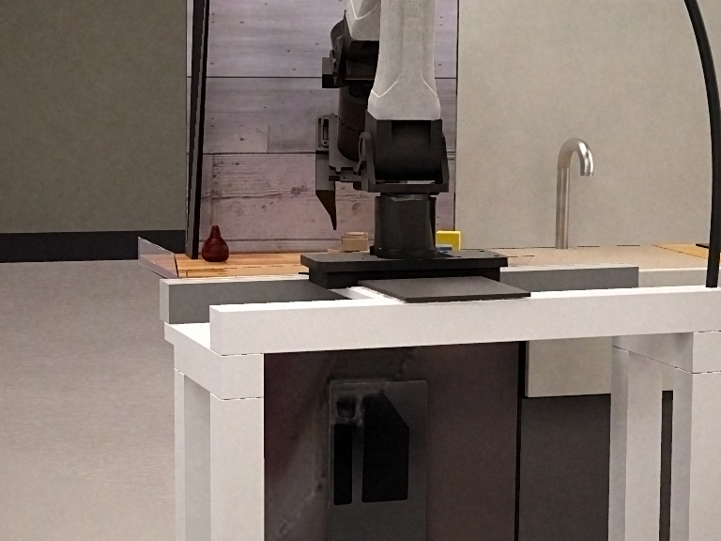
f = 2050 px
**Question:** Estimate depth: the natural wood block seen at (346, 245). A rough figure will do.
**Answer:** ~2.3 metres

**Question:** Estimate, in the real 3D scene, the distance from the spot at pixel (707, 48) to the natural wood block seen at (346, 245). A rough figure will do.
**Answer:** ~0.5 metres

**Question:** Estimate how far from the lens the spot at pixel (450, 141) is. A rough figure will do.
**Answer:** ~2.5 metres

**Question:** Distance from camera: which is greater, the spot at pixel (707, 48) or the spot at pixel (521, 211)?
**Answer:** the spot at pixel (521, 211)

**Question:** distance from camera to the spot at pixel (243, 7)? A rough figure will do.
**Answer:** ~2.4 metres

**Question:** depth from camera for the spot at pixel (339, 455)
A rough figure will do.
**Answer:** ~2.2 metres

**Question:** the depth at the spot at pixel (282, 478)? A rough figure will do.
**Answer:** ~2.2 metres

